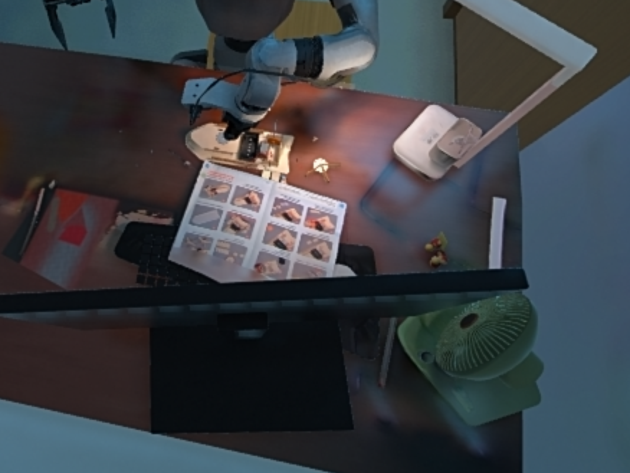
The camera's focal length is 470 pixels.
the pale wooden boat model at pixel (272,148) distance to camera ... 0.937 meters
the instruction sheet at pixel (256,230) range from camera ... 0.863 meters
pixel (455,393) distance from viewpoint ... 0.882 meters
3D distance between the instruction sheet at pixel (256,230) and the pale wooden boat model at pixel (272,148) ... 0.181 meters
